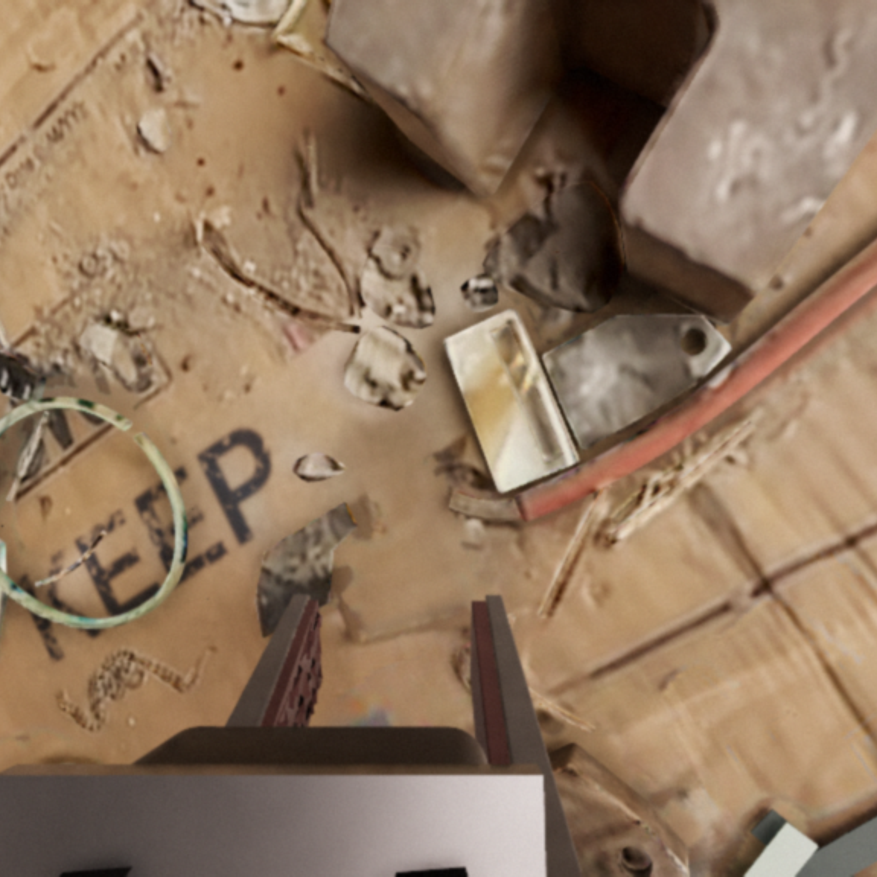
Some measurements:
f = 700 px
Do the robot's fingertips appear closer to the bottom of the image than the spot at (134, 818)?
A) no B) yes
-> A
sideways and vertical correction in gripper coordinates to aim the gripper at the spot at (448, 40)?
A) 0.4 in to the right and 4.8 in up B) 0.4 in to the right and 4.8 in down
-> A
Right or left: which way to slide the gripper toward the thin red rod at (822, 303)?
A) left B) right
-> B
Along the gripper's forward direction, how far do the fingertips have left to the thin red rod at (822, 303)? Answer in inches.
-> 1.0 in
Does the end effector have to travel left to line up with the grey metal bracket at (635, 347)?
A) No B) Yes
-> A
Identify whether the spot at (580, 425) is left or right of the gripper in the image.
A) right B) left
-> A
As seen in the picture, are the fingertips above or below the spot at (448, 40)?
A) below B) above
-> A
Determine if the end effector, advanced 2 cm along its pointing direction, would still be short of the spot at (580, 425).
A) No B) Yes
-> B
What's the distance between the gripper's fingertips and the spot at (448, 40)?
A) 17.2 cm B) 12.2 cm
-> B
